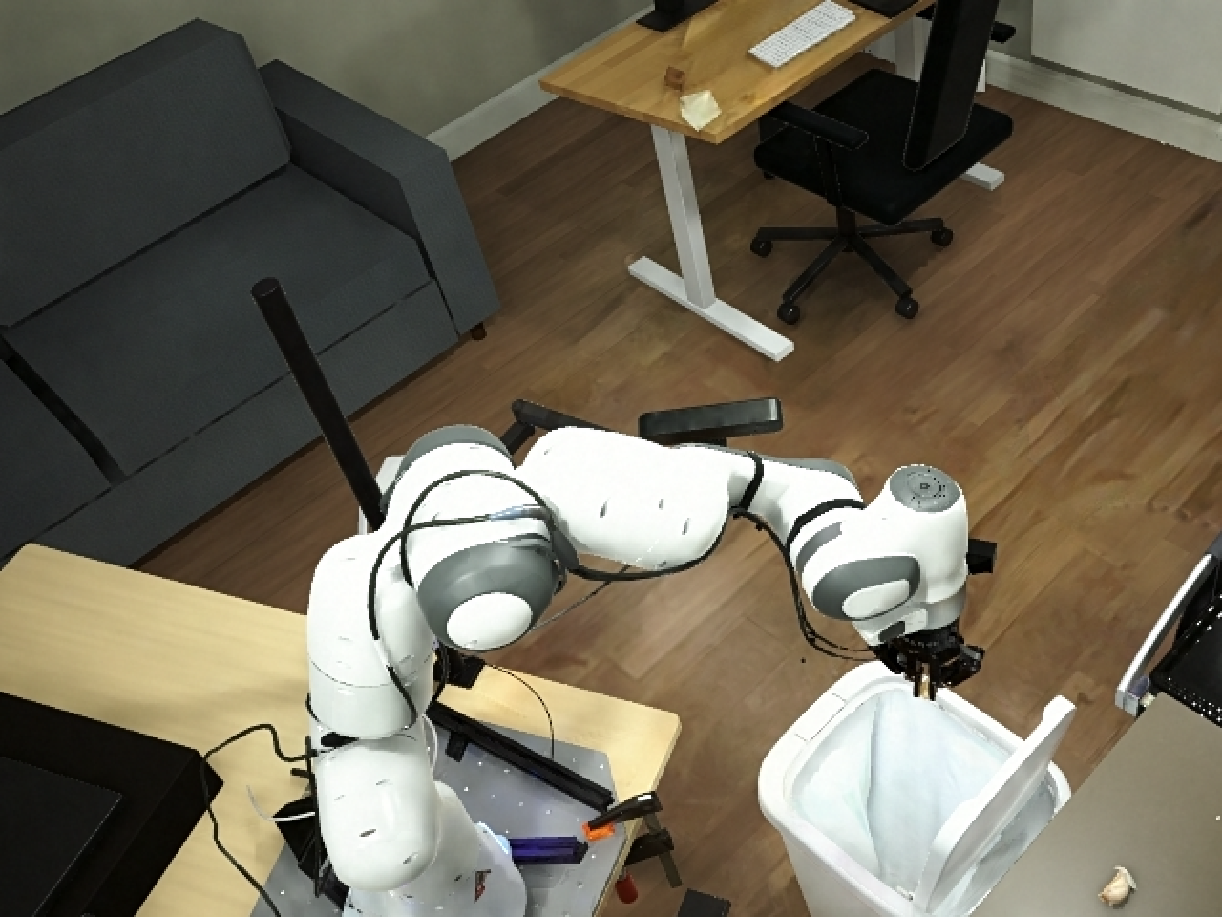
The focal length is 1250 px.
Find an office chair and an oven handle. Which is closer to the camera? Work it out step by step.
Office chair: at (884, 149), depth ≈ 296.0 cm
Oven handle: at (1125, 694), depth ≈ 148.2 cm
Comparison: 148.2 < 296.0
Answer: oven handle
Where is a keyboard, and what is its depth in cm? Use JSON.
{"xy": [776, 50], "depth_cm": 286.0}
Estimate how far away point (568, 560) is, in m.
1.021
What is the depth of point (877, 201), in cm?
283.3
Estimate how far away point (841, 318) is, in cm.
331.1
